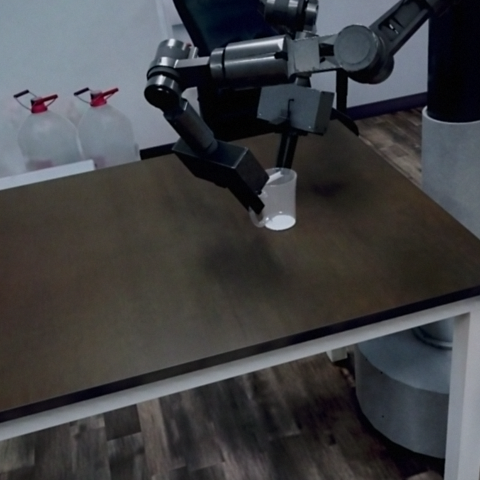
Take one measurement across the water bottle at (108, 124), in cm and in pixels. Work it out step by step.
Physical span ≈ 25.1 cm
Opposite edges: (77, 132), (130, 119)
Span in the image = √((130 − 77)² + (132 − 119)²) = 55 px
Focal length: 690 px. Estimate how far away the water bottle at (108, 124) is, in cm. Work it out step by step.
Depth = focal length × physical span / span in the image = 690 × 25.1 / 55 = 314.9 cm
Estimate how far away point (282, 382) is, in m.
2.121
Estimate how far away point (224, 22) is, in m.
2.842
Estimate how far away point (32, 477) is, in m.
1.904
